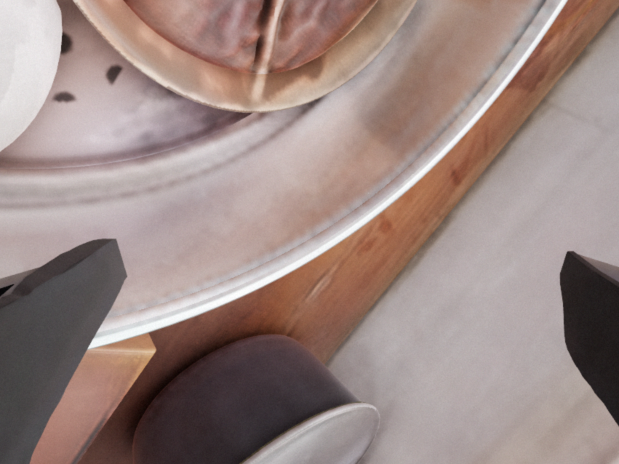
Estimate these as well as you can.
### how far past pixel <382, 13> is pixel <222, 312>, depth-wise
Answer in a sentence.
From the viewpoint, pixel <222, 312> is farther than pixel <382, 13> by approximately 10.2 centimeters.

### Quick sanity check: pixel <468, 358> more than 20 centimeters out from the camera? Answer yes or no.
yes

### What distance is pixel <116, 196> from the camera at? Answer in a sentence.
From the viewpoint of this photo, pixel <116, 196> is 19.5 centimeters away.

